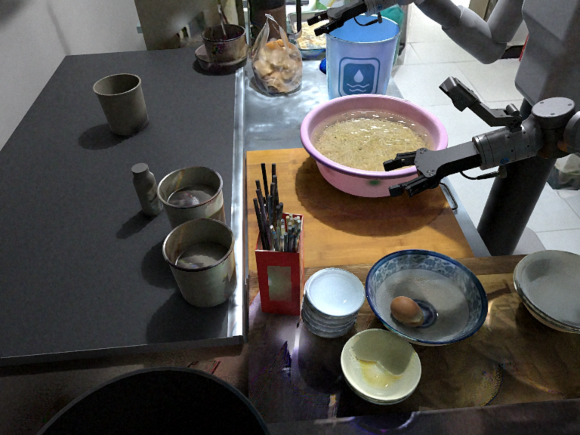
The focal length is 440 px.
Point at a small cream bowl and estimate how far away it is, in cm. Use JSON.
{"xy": [395, 368], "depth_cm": 69.1}
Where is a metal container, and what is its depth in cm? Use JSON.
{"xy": [204, 255], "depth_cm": 81.3}
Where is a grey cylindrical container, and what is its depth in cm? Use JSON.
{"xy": [125, 87], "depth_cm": 125.8}
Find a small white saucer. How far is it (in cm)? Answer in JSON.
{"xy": [334, 292], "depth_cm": 73.4}
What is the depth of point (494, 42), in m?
1.239
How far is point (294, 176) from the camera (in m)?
1.120
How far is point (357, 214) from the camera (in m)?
1.012
